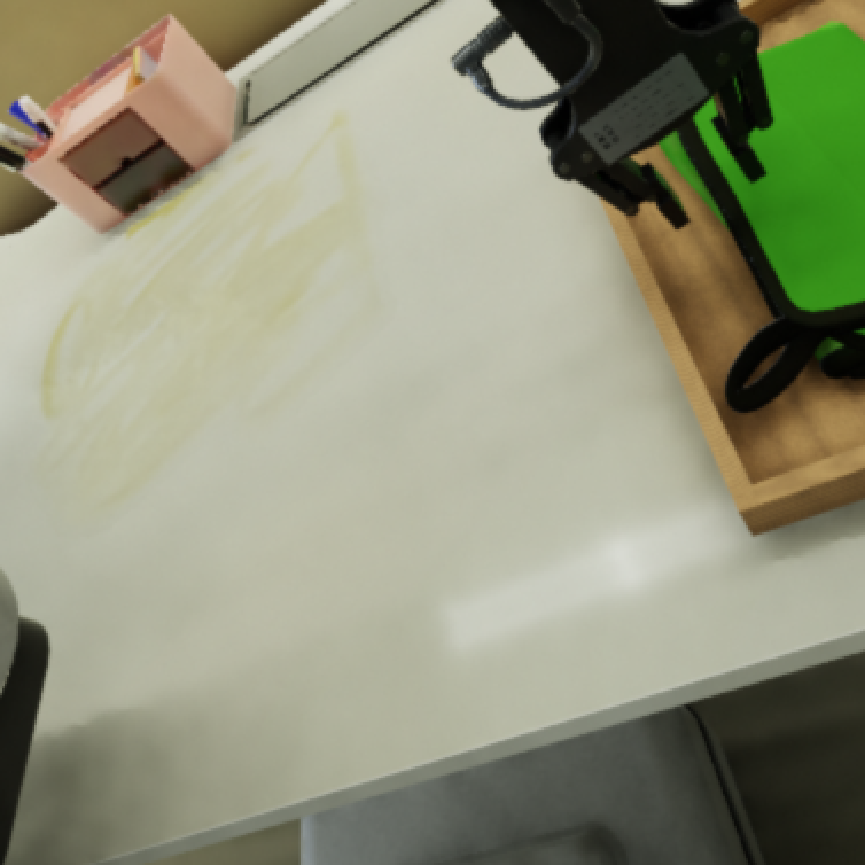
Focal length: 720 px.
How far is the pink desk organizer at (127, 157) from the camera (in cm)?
76.4
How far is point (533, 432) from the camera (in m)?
0.360
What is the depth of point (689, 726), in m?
0.773
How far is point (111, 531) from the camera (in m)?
0.496
